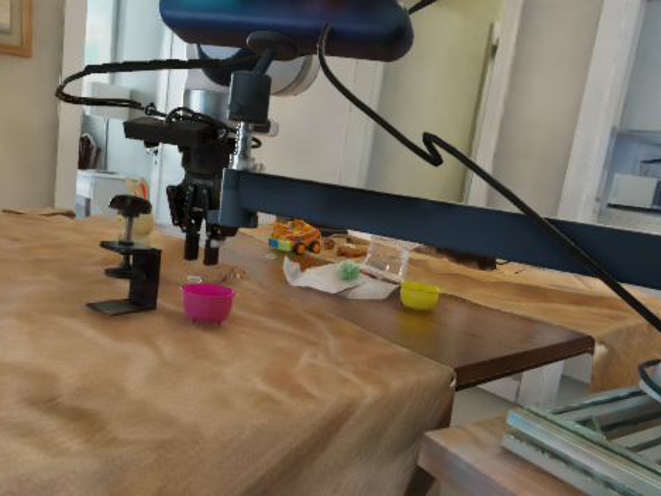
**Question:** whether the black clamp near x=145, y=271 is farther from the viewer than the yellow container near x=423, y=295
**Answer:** no

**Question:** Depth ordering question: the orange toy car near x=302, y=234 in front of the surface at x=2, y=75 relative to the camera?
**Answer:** yes

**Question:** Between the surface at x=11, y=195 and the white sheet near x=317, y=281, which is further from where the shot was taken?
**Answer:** surface at x=11, y=195

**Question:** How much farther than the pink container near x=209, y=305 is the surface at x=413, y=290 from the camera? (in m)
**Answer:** 0.240

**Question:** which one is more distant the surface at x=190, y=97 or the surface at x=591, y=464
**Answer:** surface at x=190, y=97

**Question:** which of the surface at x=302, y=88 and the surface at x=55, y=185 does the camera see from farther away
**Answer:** surface at x=55, y=185

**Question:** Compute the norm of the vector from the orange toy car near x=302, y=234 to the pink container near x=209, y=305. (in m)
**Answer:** 0.650

